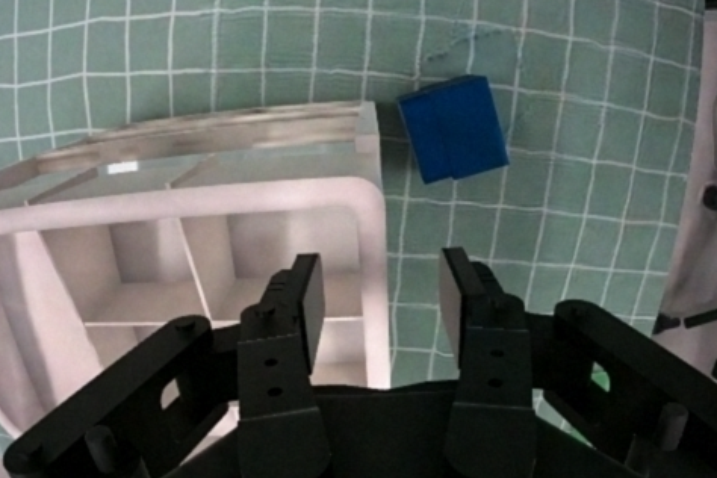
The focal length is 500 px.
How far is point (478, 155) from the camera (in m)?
0.32
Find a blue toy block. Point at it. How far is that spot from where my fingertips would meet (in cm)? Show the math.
Where the fingertips would meet: at (381, 286), depth ≈ 15.5 cm
Blue toy block: at (465, 145), depth ≈ 31.9 cm
Forward = object depth - fingertip depth = 31.9 - 15.5 = 16.4 cm
Right of the fingertips ≈ 5.9 cm
Down from the fingertips ≈ -8.7 cm
Distance = sqrt(forward^2 + right^2 + down^2) = sqrt(16.4^2 + 5.9^2 + (-8.7)^2) = 19.5 cm
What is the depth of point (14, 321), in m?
0.23
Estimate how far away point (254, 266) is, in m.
0.21
